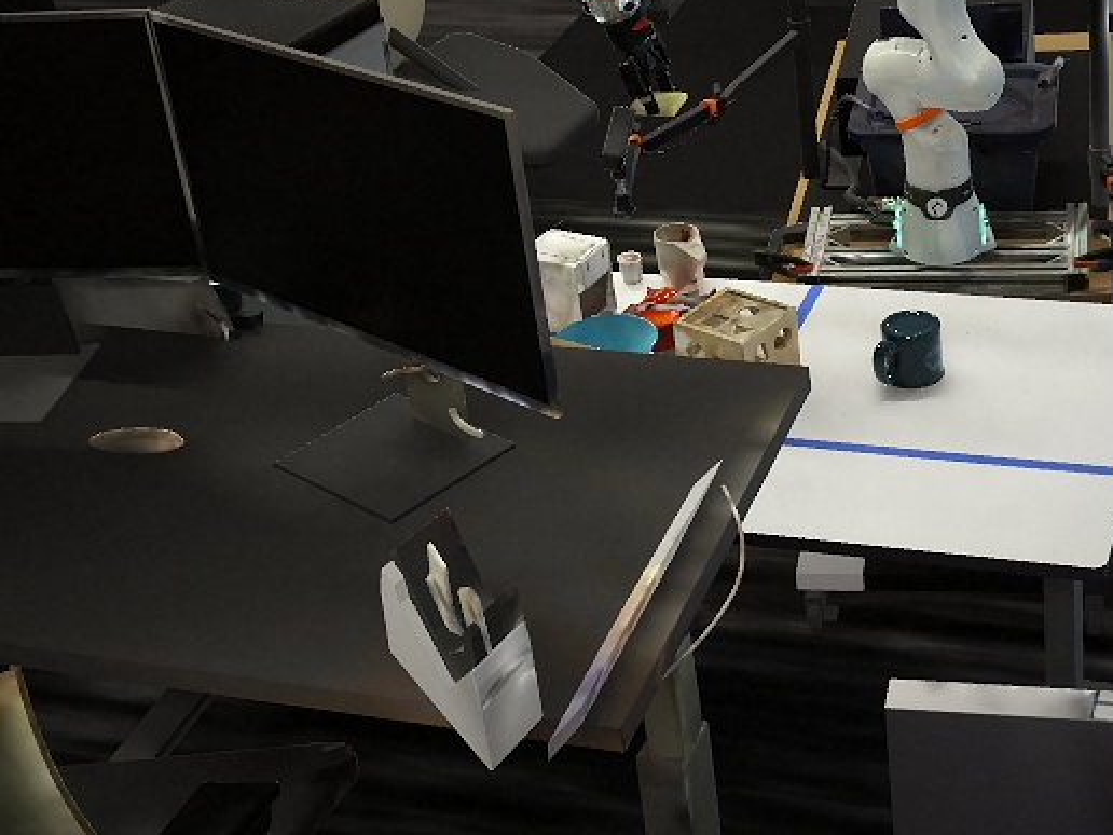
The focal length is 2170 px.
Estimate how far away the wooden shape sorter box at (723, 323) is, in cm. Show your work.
True span ≈ 19.7 cm
Edge pixels: (675, 319), (797, 329)
Apparent span = √((797 - 675)² + (329 - 319)²) = 122 px
Distance = focal length · true span / apparent span = 2170 · 19.7 / 122 = 350.4 cm
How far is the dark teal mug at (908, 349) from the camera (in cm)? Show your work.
True span ≈ 12.7 cm
Edge pixels: (908, 311), (908, 388)
Apparent span = 388 - 311 = 77 px
Distance = focal length · true span / apparent span = 2170 · 12.7 / 77 = 357.9 cm
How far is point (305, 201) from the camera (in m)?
2.502
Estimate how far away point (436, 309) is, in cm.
241.0
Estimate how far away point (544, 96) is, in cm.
521.9
